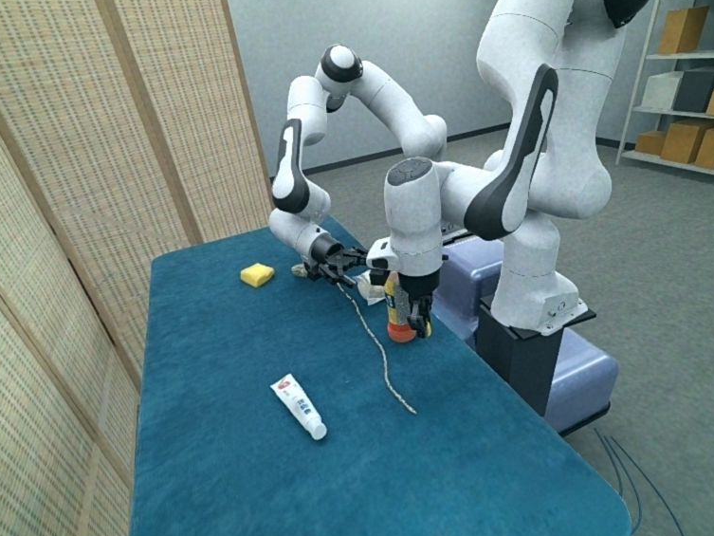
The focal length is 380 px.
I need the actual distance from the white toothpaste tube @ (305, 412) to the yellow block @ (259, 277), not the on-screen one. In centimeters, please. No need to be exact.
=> 55 cm
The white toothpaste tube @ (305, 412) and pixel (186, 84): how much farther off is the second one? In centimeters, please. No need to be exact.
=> 86 cm
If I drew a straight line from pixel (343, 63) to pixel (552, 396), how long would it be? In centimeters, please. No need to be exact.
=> 114 cm
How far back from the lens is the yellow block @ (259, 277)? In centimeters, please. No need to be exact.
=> 116 cm
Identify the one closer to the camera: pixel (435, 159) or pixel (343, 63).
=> pixel (343, 63)
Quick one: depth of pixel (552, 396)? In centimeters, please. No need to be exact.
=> 115 cm
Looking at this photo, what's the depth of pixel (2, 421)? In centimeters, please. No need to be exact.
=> 81 cm
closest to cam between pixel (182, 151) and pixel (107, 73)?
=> pixel (107, 73)
